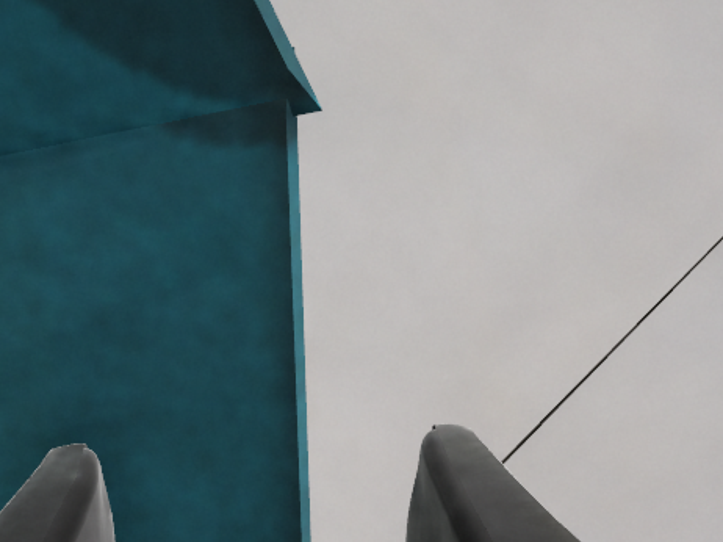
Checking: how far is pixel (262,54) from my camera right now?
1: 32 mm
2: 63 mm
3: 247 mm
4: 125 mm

4: 125 mm

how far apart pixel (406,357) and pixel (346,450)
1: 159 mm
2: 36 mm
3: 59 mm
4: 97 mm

3: 59 mm

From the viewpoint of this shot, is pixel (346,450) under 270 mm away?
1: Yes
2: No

2: No

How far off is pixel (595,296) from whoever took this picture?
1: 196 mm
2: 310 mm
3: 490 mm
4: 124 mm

3: 490 mm

